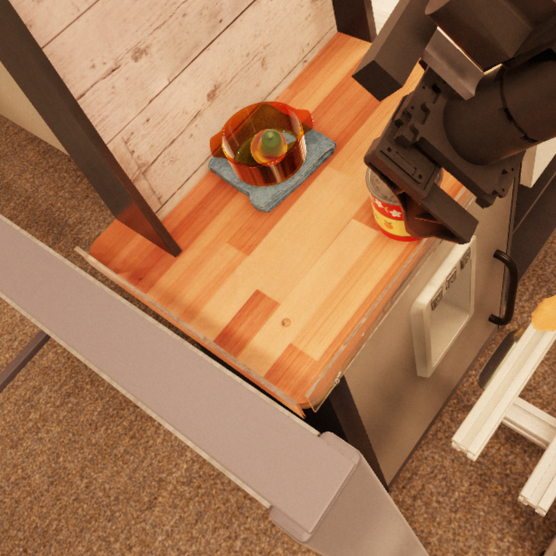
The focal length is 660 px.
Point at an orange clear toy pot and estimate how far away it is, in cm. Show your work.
Pixel: (233, 136)
Opposite edges: (235, 174), (297, 109)
Apparent size = √((297 - 235)² + (174 - 109)²) = 90 px
Real size ≈ 8.7 cm
Depth = focal length × real size / apparent size = 660 × 8.7 / 90 = 63.8 cm
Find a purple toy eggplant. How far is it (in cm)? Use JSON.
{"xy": [266, 141], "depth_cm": 59.5}
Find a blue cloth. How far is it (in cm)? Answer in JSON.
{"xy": [268, 201], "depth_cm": 63.8}
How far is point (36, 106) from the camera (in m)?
0.542
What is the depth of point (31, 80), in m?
0.493
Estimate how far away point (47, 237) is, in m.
1.419
